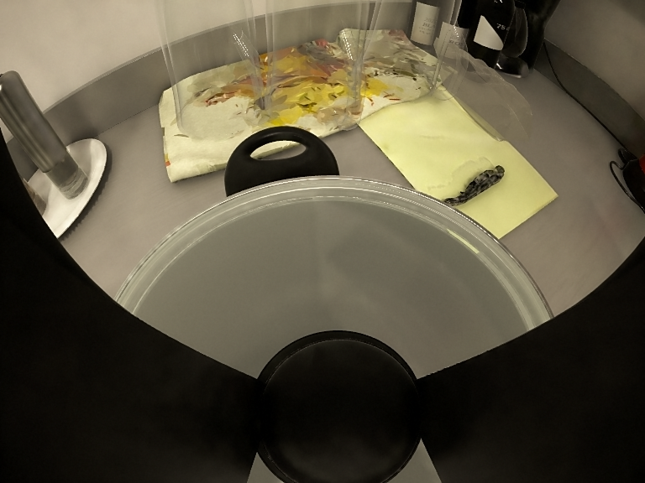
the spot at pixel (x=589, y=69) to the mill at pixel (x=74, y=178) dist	1079mm
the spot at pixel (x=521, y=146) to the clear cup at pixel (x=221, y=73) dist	440mm
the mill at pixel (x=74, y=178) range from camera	303mm
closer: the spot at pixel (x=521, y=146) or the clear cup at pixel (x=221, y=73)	The clear cup at pixel (x=221, y=73)
